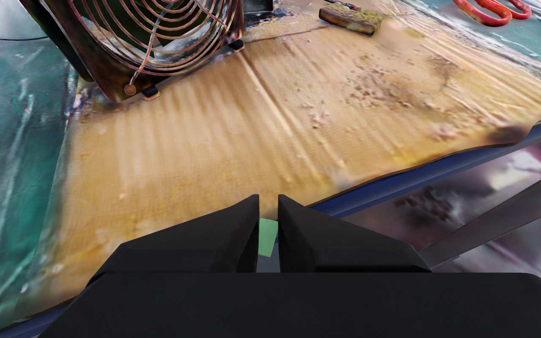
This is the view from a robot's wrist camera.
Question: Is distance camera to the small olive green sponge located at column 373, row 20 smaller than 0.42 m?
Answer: Yes.

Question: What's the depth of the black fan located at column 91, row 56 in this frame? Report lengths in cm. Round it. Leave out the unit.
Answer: 14

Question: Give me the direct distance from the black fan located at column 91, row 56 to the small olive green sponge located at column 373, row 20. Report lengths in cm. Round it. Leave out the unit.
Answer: 24

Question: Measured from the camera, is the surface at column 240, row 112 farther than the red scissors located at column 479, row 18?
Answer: No.

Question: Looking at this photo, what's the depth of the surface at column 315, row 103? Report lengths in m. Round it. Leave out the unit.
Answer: 0.18

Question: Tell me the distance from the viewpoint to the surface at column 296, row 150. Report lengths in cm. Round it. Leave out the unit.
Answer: 15

